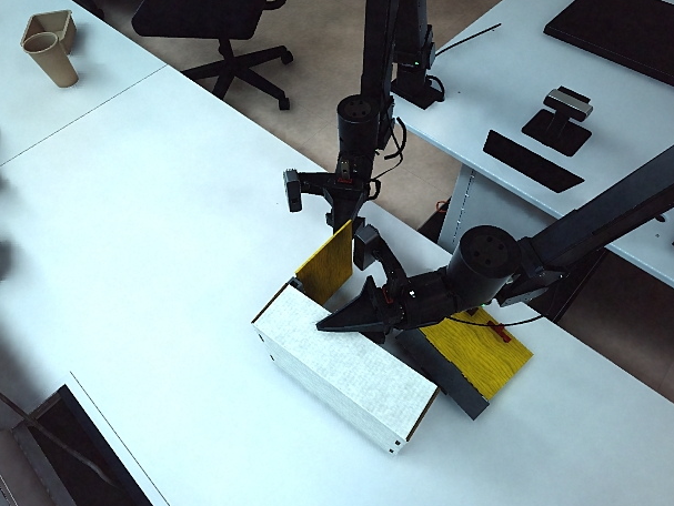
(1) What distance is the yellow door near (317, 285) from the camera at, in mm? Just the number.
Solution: 579
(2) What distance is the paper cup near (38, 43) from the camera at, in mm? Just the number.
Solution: 917
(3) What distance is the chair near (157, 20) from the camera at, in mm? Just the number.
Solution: 1557
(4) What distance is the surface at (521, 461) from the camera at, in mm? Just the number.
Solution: 528
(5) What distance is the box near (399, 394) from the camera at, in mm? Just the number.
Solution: 422
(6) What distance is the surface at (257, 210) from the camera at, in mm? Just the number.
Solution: 754
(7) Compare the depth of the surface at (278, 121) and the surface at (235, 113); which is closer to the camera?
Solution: surface at (235, 113)
